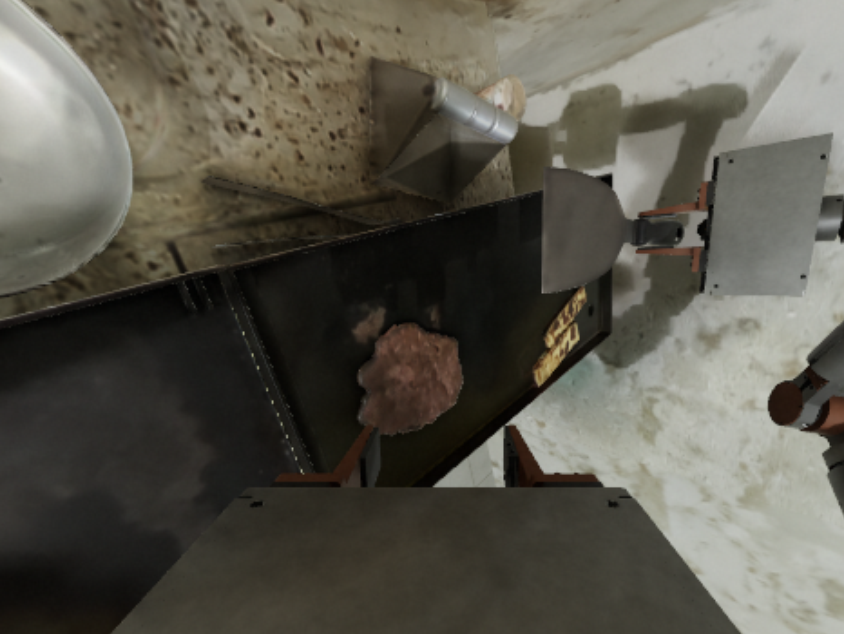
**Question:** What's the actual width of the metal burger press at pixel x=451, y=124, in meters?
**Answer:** ~0.144 m

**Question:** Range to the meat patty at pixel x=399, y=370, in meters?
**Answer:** ~0.375 m

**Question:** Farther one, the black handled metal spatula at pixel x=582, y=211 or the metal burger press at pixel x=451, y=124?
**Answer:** the metal burger press

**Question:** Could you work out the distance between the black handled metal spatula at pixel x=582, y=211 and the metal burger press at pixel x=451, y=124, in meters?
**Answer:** ~0.222 m

